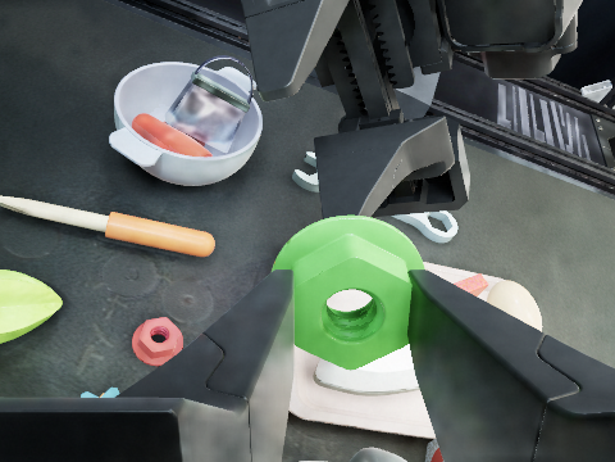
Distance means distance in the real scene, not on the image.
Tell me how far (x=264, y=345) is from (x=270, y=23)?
12.1 cm

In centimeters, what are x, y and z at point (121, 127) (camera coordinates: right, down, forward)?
(-14.2, -7.9, 39.6)

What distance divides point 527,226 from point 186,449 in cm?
57.5

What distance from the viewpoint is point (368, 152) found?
8.61 inches

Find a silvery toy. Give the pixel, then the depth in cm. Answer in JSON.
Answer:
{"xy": [218, 118], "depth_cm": 44.4}

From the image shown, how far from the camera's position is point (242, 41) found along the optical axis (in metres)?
0.600

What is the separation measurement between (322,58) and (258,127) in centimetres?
19.9

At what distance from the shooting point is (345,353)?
0.109 m

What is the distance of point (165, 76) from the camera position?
460 mm

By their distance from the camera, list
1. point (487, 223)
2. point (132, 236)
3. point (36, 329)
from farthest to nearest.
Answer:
point (487, 223) → point (132, 236) → point (36, 329)

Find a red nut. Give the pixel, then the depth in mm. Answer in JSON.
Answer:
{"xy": [141, 336], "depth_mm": 336}

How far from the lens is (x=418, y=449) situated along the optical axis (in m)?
0.364

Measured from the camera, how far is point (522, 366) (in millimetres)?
66

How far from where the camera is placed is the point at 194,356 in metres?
0.068

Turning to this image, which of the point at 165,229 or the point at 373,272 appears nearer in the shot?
the point at 373,272

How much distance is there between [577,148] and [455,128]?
1.766 feet

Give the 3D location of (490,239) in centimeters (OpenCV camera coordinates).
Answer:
(18.0, 0.8, 52.8)

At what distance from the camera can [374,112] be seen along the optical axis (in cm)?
23.9

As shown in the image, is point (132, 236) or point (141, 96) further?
point (141, 96)

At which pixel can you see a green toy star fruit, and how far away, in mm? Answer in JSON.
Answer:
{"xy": [14, 293], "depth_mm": 303}

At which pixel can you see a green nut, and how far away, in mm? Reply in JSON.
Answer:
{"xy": [365, 258], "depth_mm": 101}
